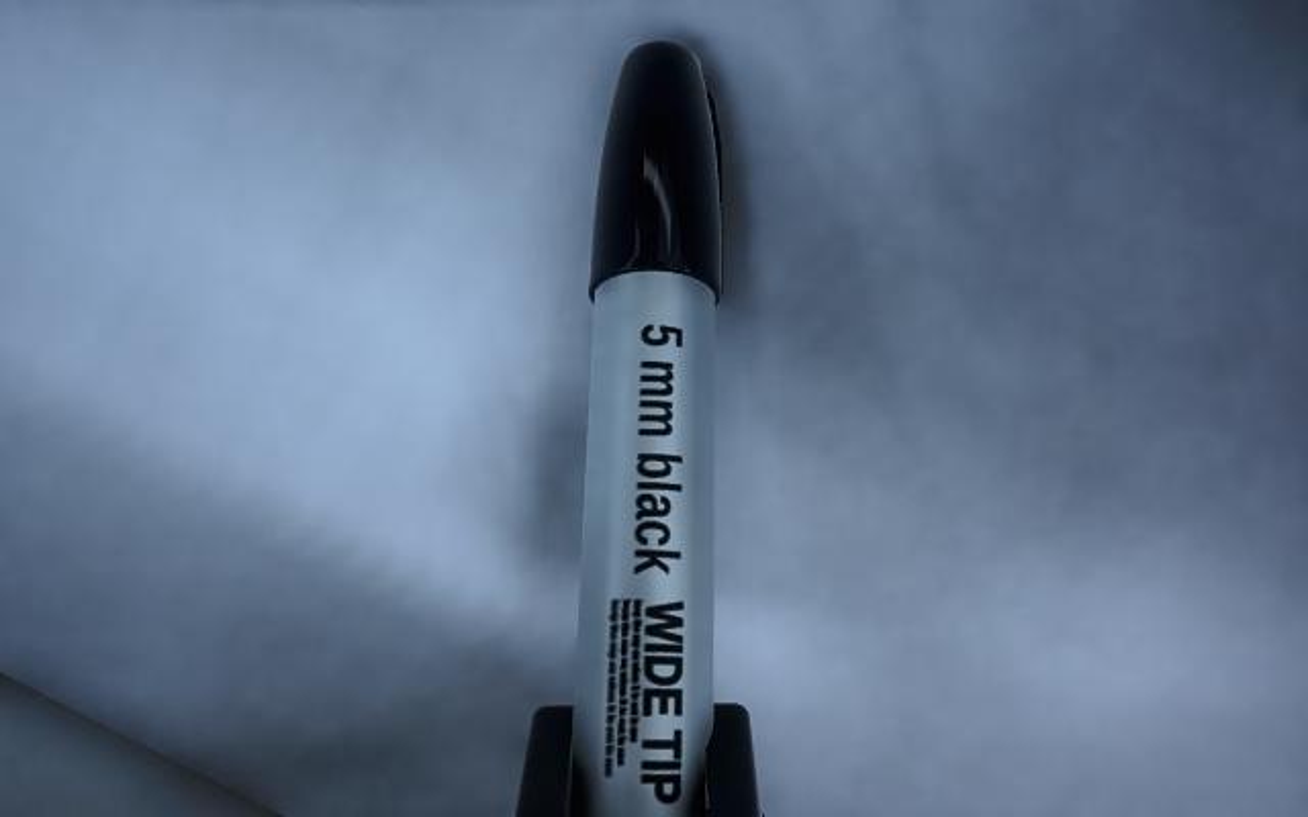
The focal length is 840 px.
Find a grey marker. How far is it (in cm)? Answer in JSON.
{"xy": [628, 713], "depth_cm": 11.5}
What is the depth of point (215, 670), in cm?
17.9
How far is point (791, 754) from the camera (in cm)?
17.7
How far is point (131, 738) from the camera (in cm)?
18.0
